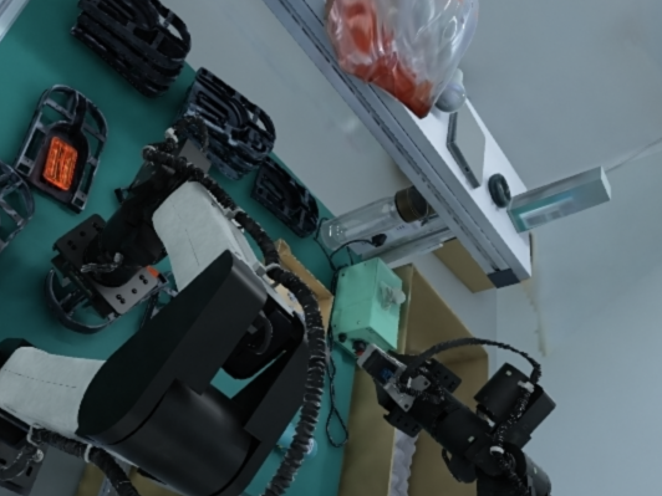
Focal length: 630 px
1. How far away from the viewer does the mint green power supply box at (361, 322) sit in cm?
113.6 cm
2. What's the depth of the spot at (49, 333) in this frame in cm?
70.2 cm
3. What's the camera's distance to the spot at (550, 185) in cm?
107.2 cm
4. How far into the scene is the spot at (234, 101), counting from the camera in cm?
102.7 cm
